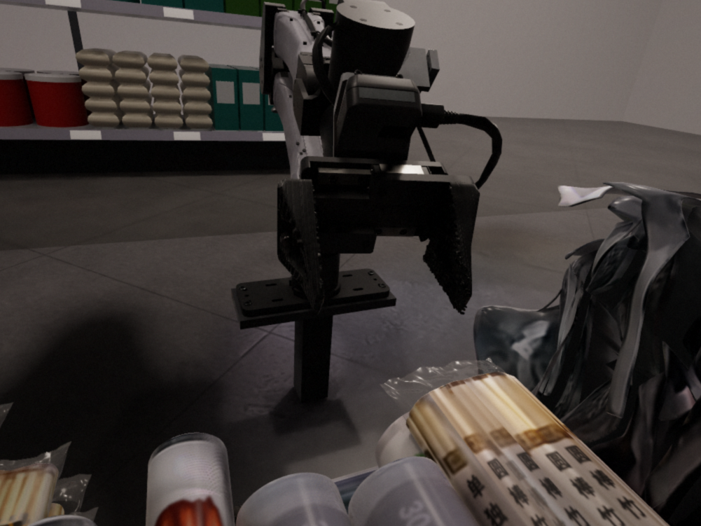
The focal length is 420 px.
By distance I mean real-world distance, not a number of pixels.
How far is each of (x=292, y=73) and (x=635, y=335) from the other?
0.43 meters

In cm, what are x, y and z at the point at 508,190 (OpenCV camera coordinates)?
(68.8, -31.8, 183.8)

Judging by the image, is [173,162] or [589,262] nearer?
[589,262]

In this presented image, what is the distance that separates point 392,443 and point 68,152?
1.75m

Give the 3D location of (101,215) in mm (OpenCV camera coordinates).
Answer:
(-726, -139, 1230)

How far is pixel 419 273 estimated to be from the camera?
104.5cm

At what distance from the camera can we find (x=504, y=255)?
1183 mm

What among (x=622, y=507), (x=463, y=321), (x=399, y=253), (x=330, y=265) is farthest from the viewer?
(x=399, y=253)

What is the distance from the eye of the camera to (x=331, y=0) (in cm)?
160.2

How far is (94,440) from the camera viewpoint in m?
0.54

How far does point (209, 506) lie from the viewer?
17.7 centimetres

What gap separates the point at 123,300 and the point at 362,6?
0.75 meters

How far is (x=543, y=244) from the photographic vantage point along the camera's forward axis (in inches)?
50.47

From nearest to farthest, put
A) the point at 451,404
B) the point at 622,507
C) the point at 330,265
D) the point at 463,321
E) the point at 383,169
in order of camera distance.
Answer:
the point at 622,507 < the point at 451,404 < the point at 383,169 < the point at 330,265 < the point at 463,321

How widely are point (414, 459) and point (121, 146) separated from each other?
1752 mm

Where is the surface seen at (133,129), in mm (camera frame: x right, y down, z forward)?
(-791, -488, 1539)

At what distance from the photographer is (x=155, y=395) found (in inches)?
24.46

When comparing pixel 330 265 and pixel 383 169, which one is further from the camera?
pixel 330 265

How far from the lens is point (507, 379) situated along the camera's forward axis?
0.806 ft

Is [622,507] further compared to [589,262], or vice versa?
[589,262]

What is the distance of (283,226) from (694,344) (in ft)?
0.80

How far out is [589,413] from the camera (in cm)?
27.0

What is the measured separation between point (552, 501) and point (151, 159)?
178.4cm
